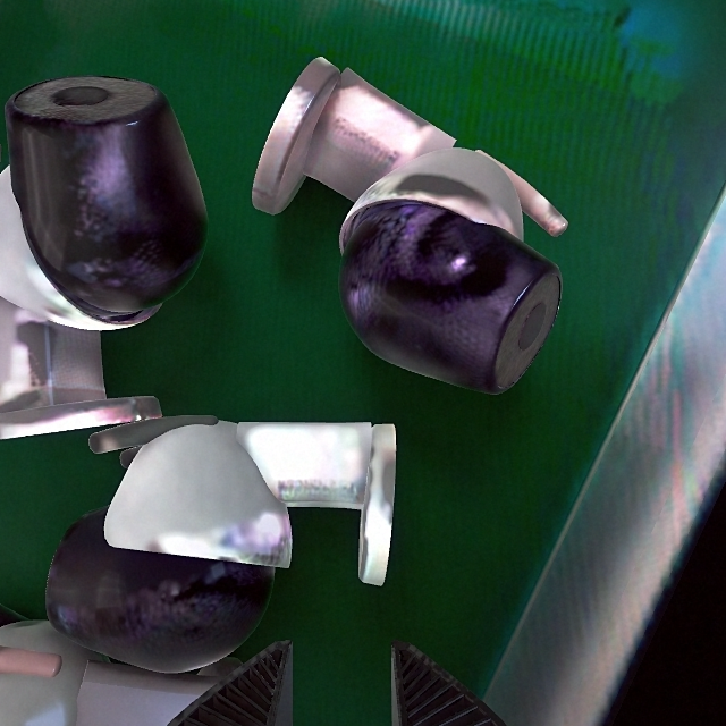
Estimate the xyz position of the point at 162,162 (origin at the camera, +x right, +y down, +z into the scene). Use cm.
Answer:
(-8.0, -8.0, 22.8)

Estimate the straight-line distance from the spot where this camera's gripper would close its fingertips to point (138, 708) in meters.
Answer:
0.146

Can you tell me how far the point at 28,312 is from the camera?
263 mm

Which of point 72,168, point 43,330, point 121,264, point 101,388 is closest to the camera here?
point 72,168

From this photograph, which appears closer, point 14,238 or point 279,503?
point 14,238

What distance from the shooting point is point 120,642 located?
0.236 meters

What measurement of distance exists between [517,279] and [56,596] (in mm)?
244

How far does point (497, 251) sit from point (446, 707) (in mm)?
164

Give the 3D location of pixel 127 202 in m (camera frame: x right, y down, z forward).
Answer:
(-0.093, -0.064, 0.224)

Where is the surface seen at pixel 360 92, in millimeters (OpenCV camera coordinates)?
(-1, -131, 274)

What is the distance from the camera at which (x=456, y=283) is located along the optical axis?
22.5cm

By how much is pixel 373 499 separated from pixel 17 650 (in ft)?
0.528

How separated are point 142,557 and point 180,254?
0.130 metres

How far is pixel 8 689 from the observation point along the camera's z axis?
0.745 ft

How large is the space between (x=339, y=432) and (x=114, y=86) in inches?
6.98

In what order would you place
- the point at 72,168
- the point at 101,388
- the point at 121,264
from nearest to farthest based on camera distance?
the point at 72,168 → the point at 121,264 → the point at 101,388

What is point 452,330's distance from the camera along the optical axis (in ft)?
0.737

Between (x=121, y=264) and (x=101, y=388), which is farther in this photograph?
(x=101, y=388)

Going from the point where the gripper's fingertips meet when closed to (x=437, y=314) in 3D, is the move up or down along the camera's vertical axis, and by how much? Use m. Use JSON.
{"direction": "up", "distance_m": 0.105}

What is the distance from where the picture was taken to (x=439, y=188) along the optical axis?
241 millimetres

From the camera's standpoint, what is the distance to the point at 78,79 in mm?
239

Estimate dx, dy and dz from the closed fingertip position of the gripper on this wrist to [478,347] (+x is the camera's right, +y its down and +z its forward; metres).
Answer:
(0.050, -0.092, 0.069)

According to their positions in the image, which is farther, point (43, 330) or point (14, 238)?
point (43, 330)

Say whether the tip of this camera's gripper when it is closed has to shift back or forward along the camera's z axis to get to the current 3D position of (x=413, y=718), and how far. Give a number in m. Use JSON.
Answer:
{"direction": "back", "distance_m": 0.028}

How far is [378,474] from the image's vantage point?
0.252 meters

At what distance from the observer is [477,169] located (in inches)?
10.12

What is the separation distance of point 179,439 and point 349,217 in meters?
0.129
